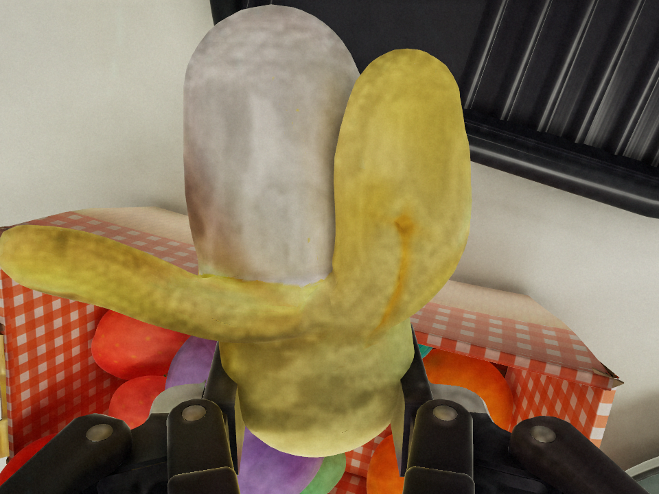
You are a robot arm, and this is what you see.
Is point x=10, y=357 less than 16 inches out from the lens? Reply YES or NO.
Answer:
YES
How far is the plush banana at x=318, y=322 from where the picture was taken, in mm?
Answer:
I'd estimate 129 millimetres.
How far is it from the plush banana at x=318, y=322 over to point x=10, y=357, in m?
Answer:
Best guess: 0.24 metres.
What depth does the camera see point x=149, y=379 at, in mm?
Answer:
Looks like 328 millimetres.
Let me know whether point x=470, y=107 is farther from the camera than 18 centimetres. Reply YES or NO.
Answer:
YES
